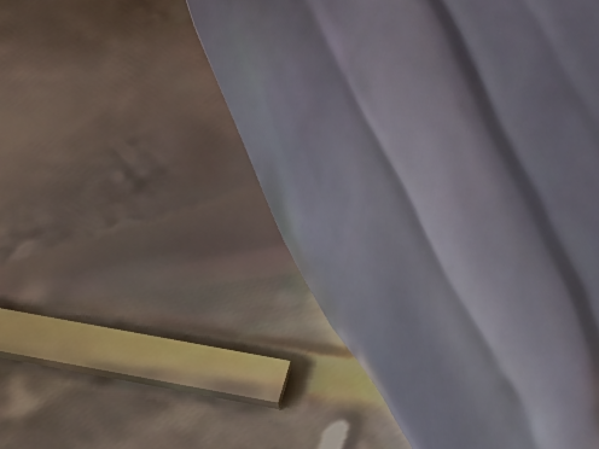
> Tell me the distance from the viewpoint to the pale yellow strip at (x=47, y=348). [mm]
about 905mm
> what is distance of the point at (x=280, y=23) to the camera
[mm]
about 954mm
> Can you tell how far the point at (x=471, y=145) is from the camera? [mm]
about 877mm
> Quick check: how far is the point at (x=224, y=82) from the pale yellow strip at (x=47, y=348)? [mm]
about 159mm
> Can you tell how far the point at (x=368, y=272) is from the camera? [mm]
about 896mm
